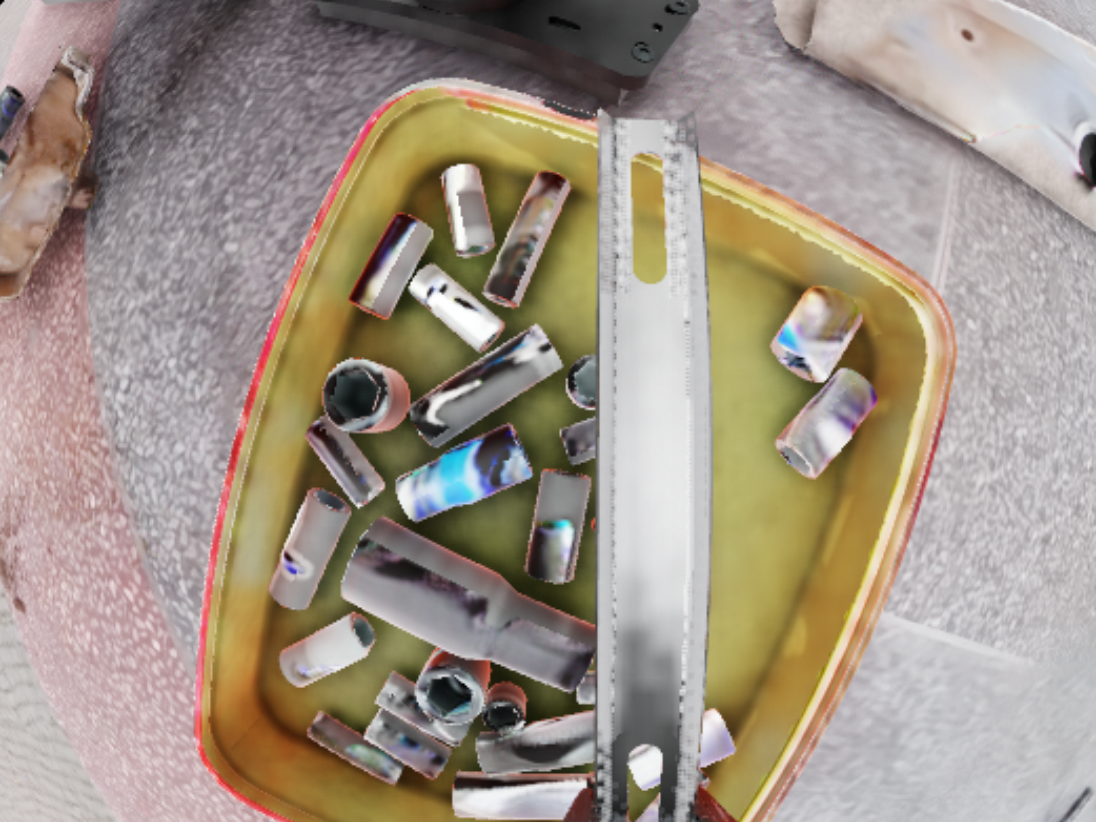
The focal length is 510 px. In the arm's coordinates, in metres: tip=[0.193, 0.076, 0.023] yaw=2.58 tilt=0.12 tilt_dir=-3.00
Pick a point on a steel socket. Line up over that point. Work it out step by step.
Steel socket: pixel (564, 520)
Where the gripper would land: (602, 651)
Error right in the image: about -0.015 m
Error up in the image: about 0.059 m
Image right, in the arm's axes = (cos(yaw), sin(yaw)) = (cos(2.58), sin(2.58)) = (-0.846, 0.533)
Image up, in the arm's axes = (-sin(yaw), cos(yaw)) = (-0.533, -0.846)
Move = error right * image right + error up * image up = -0.015 * (-0.846, 0.533) + 0.059 * (-0.533, -0.846) = (-0.019, -0.058) m
Target = tip + move = (0.193, 0.076) + (-0.019, -0.058) = (0.174, 0.018) m
Distance to move = sqrt((-0.019)^2 + (-0.058)^2) = 0.061 m
Lined up to begin with (within 0.02 m)? 0.061 >= 0.02, so no
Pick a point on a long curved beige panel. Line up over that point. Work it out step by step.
Long curved beige panel: pixel (937, 55)
Where the gripper would land: (602, 651)
Error right in the image: about 0.178 m
Error up in the image: about 0.292 m
Image right, in the arm's axes = (cos(yaw), sin(yaw)) = (cos(2.58), sin(2.58)) = (-0.846, 0.533)
Image up, in the arm's axes = (-sin(yaw), cos(yaw)) = (-0.533, -0.846)
Move = error right * image right + error up * image up = 0.178 * (-0.846, 0.533) + 0.292 * (-0.533, -0.846) = (-0.306, -0.152) m
Target = tip + move = (0.193, 0.076) + (-0.306, -0.152) = (-0.113, -0.076) m
Distance to move = sqrt((-0.306)^2 + (-0.152)^2) = 0.342 m
Lined up to begin with (within 0.02 m)? 0.342 >= 0.02, so no
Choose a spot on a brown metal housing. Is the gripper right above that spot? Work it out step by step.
Brown metal housing: pixel (80, 192)
Where the gripper would land: (602, 651)
Error right in the image: about -0.294 m
Error up in the image: about 0.229 m
Image right, in the arm's axes = (cos(yaw), sin(yaw)) = (cos(2.58), sin(2.58)) = (-0.846, 0.533)
Image up, in the arm's axes = (-sin(yaw), cos(yaw)) = (-0.533, -0.846)
Move = error right * image right + error up * image up = -0.294 * (-0.846, 0.533) + 0.229 * (-0.533, -0.846) = (0.127, -0.350) m
Target = tip + move = (0.193, 0.076) + (0.127, -0.350) = (0.320, -0.274) m
Distance to move = sqrt(0.127^2 + (-0.350)^2) = 0.372 m
Lined up (within 0.02 m)? 0.372 >= 0.02, so no
